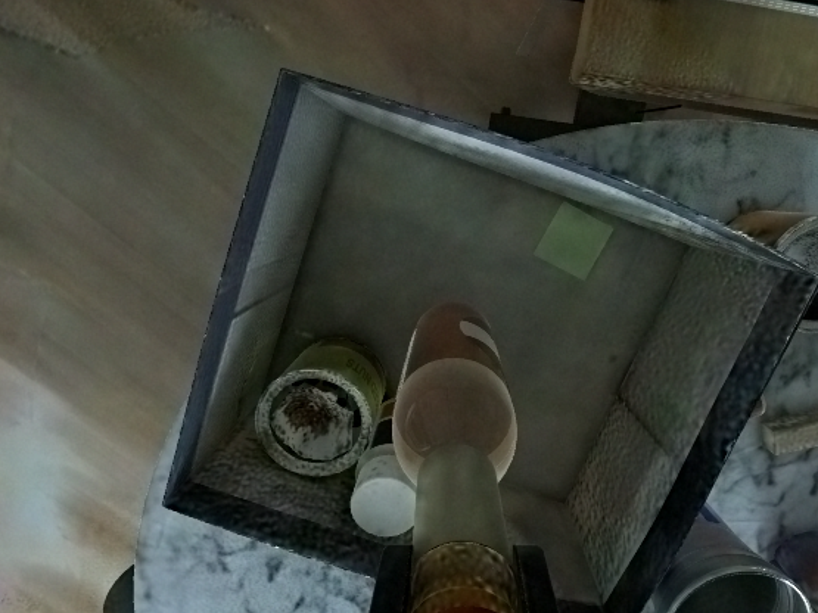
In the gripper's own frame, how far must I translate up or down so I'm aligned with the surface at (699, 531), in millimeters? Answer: down 145
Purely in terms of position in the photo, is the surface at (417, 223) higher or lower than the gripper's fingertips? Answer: Higher
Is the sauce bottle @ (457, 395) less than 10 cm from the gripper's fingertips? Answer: Yes
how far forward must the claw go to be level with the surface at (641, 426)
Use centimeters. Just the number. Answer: 19.4
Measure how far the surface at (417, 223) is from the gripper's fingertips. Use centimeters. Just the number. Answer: 24.7
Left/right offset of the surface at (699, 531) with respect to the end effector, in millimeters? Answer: right 172
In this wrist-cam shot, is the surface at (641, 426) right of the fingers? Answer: Yes
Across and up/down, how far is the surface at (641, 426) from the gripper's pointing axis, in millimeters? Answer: right 148, down 93
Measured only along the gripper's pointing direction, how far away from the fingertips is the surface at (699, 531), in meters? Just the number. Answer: 0.152
